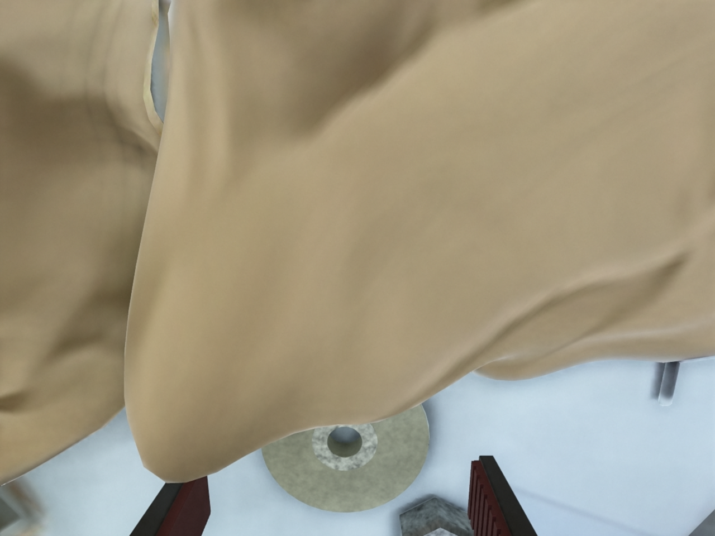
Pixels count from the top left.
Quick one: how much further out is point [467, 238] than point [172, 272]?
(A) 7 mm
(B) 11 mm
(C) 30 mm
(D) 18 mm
C

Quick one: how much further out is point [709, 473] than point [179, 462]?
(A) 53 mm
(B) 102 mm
B

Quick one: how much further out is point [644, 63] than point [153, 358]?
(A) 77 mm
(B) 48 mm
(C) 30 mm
C

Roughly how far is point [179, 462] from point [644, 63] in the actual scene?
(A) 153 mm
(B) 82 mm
A

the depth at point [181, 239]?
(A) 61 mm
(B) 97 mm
B

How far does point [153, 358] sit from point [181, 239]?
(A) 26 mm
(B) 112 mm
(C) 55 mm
A

